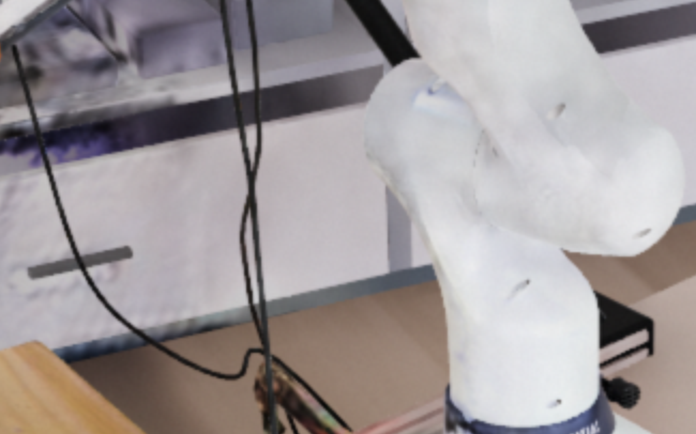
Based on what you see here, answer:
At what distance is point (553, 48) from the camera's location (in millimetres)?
2158

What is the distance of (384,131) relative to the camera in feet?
7.473

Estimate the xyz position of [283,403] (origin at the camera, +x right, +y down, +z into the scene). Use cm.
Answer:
(-5.2, 15.1, 258.1)

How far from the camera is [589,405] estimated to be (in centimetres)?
232.2

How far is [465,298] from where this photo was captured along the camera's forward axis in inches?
89.67

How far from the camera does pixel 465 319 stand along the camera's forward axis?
7.495 ft

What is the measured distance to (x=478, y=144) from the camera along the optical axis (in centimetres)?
222.3

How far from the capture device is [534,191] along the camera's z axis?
218.8 cm

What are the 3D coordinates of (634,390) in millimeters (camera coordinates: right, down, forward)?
(214, 130, 2364)

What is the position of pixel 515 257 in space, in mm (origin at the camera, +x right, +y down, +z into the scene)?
(121, 29, 2297)

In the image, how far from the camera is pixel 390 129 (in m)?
2.272

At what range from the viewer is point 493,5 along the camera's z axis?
6.957 ft

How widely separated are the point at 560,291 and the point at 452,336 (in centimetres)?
8.6
